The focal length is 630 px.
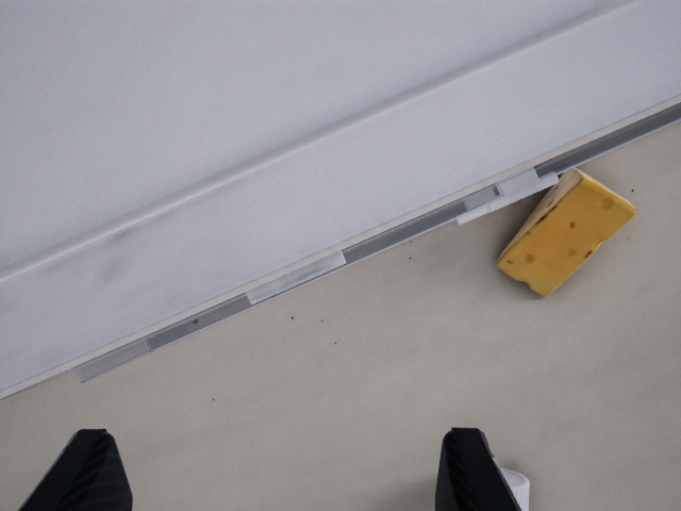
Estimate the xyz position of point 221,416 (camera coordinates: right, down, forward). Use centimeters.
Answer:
(-6.6, 9.0, 35.5)

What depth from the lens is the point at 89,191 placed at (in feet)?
0.410

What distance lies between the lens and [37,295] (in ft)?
0.399

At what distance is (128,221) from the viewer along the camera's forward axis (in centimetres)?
12.2

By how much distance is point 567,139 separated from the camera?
4.72 inches

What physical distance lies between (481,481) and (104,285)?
3.03 inches

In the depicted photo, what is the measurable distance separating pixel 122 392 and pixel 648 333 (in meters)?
0.295

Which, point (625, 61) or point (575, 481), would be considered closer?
point (625, 61)

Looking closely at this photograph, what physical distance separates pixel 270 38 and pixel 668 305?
0.306 m

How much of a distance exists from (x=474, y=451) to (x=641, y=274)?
0.295 m

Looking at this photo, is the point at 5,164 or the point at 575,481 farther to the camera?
the point at 575,481

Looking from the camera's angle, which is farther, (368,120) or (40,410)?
(40,410)

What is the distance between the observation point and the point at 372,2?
0.124 meters

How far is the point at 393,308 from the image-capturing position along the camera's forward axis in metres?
0.354

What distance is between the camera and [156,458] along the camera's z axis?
1.165ft

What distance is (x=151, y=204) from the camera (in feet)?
0.406

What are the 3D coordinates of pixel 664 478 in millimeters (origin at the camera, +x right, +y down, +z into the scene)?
(178, 122, 347)
